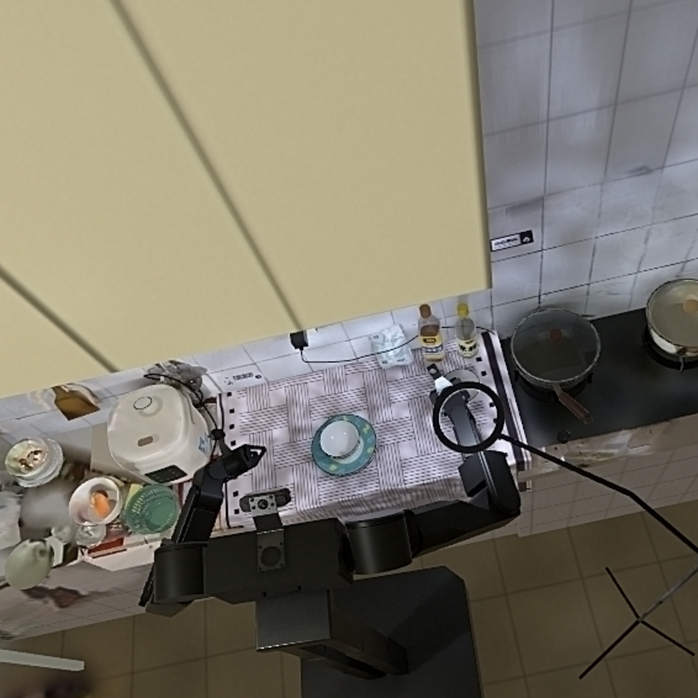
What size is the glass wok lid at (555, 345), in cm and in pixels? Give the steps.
Real size ≈ 25.7 cm
Endpoints: (510, 345), (599, 345)
Size in the image = 599 - 510 = 89 px
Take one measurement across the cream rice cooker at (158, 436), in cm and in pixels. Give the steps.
Real size ≈ 29.8 cm
Endpoints: (142, 388), (174, 484)
Size in the image = √((174 - 142)² + (484 - 388)²) = 101 px
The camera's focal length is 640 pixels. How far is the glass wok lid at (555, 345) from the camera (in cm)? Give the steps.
Depth = focal length · real size / size in the image = 640 · 25.7 / 89 = 184.8 cm
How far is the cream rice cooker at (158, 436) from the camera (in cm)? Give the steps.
Depth = focal length · real size / size in the image = 640 · 29.8 / 101 = 188.8 cm
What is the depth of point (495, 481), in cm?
149.2
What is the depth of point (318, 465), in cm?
185.3
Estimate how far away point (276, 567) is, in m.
1.207
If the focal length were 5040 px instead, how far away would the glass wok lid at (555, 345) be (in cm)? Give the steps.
Depth = focal length · real size / size in the image = 5040 · 25.7 / 89 = 1455.4 cm
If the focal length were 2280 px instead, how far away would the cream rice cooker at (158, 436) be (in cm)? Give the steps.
Depth = focal length · real size / size in the image = 2280 · 29.8 / 101 = 672.7 cm
